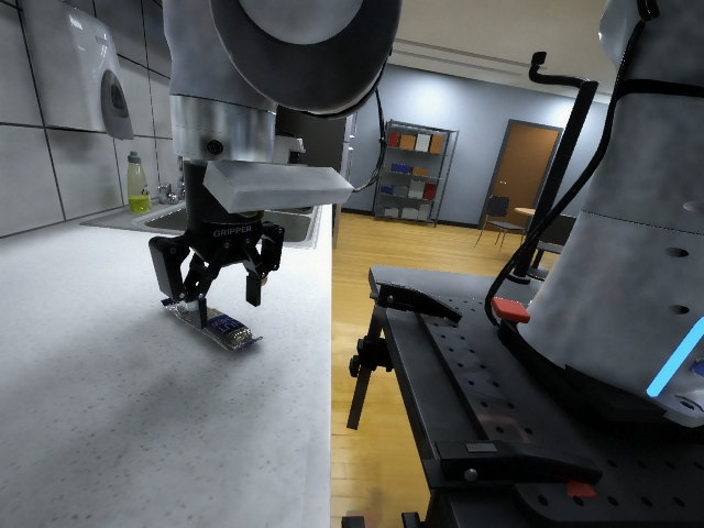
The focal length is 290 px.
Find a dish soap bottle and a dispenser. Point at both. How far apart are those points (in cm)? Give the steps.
Dish soap bottle: at (135, 205), depth ≈ 78.0 cm
Dispenser: at (116, 123), depth ≈ 64.8 cm
Difference in the image plane ≈ 16.7 cm
Depth difference = 78.0 − 64.8 = 13.2 cm
Distance = √(difference in the image plane² + depth difference²) = √(16.7² + 13.2²) = 21.3 cm
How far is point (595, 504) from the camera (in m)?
0.19
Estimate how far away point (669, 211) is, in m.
0.22
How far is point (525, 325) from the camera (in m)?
0.32
